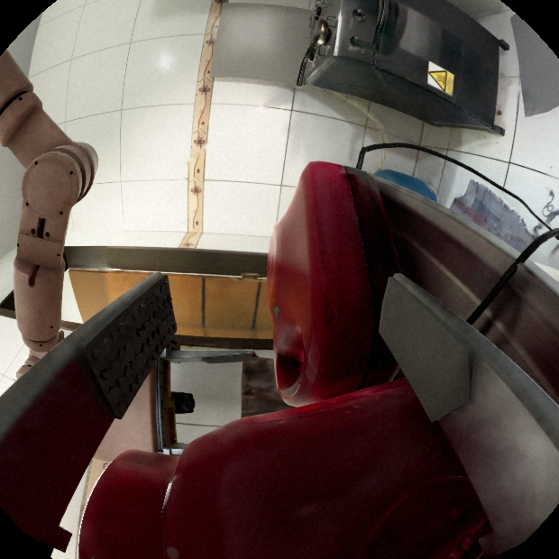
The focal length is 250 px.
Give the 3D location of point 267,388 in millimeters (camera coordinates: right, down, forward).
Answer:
(-19, 171, 363)

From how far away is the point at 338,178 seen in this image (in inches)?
6.88

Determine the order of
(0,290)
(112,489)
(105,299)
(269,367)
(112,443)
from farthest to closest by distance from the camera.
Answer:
(105,299), (0,290), (269,367), (112,443), (112,489)

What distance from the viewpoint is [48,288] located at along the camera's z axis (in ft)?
0.576

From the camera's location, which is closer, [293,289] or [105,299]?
[293,289]

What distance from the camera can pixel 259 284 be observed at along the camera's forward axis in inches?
51.45

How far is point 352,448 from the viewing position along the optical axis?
6.2cm

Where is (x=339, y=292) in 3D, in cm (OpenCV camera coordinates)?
(3.4, 0.7, 13.6)

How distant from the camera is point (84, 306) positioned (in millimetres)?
1235

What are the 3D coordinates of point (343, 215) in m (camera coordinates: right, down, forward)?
(0.043, -0.043, 0.159)

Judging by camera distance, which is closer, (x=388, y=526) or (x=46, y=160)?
(x=388, y=526)

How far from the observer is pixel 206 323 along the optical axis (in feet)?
4.537

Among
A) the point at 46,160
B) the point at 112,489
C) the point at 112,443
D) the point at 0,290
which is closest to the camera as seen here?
the point at 112,489

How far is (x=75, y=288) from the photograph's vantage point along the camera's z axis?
1.175 meters

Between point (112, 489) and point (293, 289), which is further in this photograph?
point (293, 289)

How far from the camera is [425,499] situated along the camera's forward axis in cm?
4.1

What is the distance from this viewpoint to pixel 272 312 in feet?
0.769

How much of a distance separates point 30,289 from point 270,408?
35.7 centimetres

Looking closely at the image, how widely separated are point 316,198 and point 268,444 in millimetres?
150

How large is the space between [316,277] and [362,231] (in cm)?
4.7

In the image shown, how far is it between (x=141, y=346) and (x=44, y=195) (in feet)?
0.691

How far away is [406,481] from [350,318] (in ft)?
0.300

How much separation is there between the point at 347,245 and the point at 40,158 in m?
0.270
